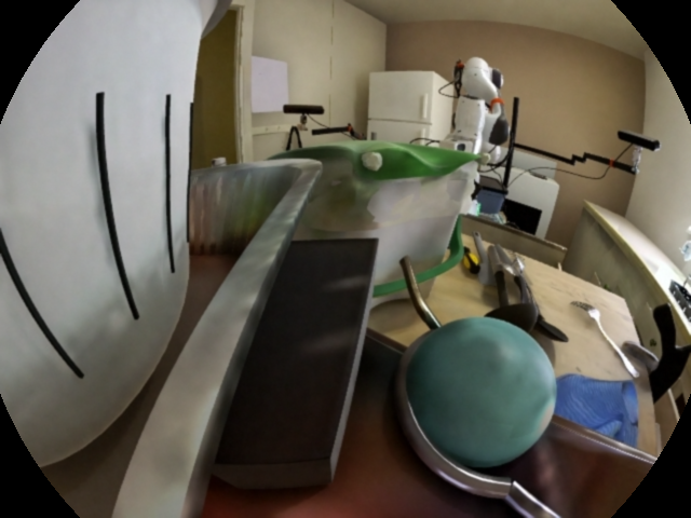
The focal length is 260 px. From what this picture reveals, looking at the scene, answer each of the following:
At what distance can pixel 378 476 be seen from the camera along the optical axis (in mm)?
66

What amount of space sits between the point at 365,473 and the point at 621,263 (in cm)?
169.1

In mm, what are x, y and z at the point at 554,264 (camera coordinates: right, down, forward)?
(784, 22, 735)

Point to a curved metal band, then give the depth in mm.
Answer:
(402, 404), 86 mm

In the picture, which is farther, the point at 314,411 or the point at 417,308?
the point at 417,308

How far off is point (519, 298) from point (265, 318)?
47.7 centimetres

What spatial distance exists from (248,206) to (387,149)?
12.1cm

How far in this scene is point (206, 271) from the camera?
0.171 m

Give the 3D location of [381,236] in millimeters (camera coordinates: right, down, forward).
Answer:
(38, -23, 263)

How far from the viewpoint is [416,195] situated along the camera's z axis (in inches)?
9.96

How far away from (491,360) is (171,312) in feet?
0.380

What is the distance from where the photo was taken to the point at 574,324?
323 millimetres

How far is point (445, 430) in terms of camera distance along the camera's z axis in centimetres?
6.8

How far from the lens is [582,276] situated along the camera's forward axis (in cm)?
139.4

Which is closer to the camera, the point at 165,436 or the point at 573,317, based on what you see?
the point at 165,436

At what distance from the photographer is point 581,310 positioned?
35.3 centimetres

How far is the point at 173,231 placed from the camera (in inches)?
2.87

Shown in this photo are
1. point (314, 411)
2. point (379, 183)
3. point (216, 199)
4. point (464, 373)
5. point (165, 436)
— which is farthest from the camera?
point (379, 183)
